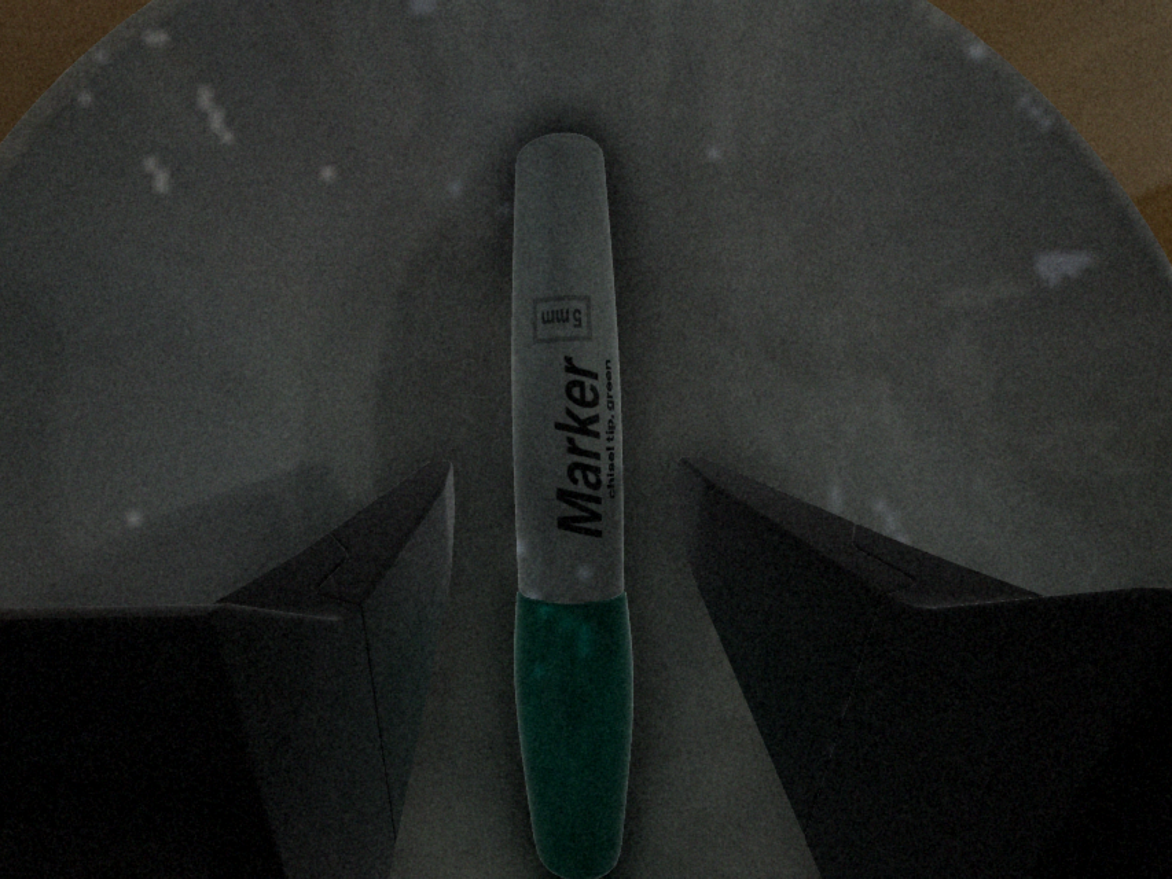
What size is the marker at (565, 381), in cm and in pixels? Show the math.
Real size: about 8.3 cm
Endpoints: (560, 133), (570, 602)
Size in the image = sqrt((570 - 560)^2 + (602 - 133)^2) = 469 px
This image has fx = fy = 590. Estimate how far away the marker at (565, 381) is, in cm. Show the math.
Depth = focal length * real size / size in the image = 590 * 8.3 / 469 = 10.4 cm
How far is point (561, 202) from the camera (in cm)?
10.3
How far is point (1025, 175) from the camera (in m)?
0.084
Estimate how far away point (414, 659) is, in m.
0.077
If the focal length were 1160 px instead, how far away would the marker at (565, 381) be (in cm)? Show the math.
Depth = focal length * real size / size in the image = 1160 * 8.3 / 469 = 20.5 cm
